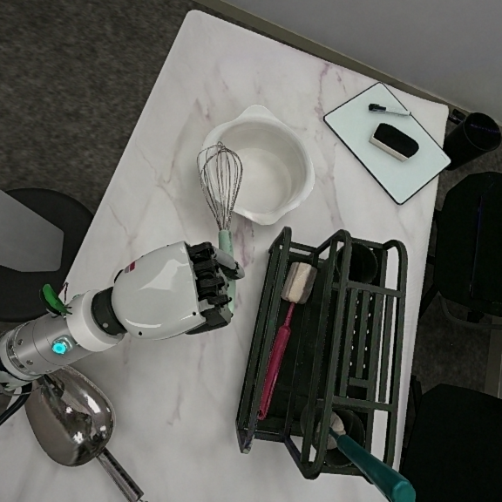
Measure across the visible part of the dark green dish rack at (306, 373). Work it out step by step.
True size ≈ 35.1 cm
Opposite edges: (312, 480), (330, 237)
Size in pixels = √((330 - 312)² + (480 - 237)²) = 244 px
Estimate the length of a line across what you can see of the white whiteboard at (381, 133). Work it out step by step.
True size ≈ 29.6 cm
Opposite edges: (350, 98), (426, 184)
Size in pixels = √((426 - 350)² + (184 - 98)²) = 115 px
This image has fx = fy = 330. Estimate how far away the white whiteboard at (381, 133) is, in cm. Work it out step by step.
Distance from the camera = focal length × true size / size in pixels = 330 × 29.6 / 115 = 84.9 cm
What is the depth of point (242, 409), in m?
0.539
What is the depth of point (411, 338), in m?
0.727
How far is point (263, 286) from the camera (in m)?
0.664
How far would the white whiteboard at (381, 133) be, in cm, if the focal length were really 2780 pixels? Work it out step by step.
Distance from the camera = focal length × true size / size in pixels = 2780 × 29.6 / 115 = 715.5 cm
